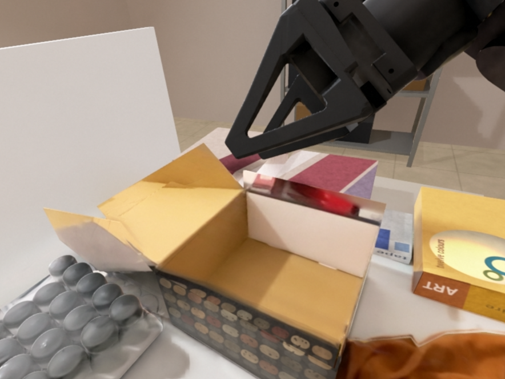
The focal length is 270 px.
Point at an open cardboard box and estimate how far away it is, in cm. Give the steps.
Pixel: (216, 246)
Endpoints: (200, 341), (256, 172)
Apparent size = √((256 − 200)² + (341 − 172)²) = 178 px
True size ≈ 30.4 cm
Distance = focal length × true size ÷ apparent size = 270 × 30.4 ÷ 178 = 46.1 cm
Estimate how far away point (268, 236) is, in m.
0.583
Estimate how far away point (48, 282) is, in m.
0.471
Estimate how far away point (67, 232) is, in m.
0.451
